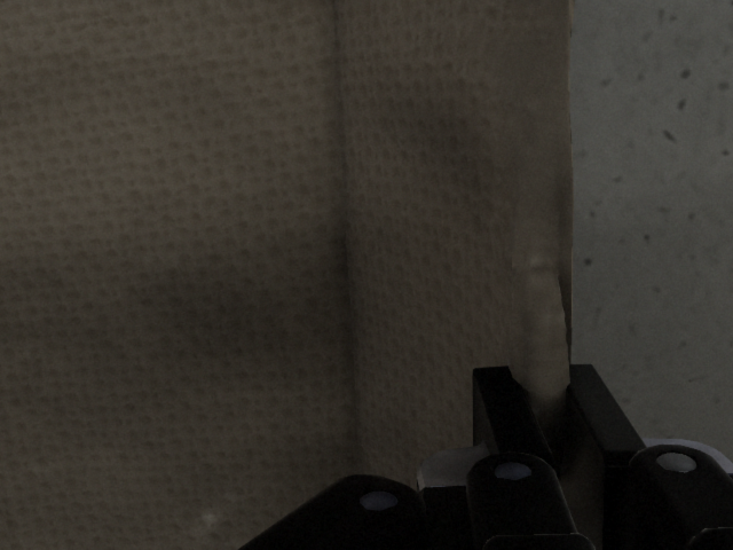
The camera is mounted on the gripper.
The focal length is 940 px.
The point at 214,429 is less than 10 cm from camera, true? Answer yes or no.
no

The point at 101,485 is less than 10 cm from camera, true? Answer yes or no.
no

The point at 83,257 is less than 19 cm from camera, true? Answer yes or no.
no

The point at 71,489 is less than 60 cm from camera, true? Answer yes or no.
yes

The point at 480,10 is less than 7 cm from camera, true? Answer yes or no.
no

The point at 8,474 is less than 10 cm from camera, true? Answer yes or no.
no

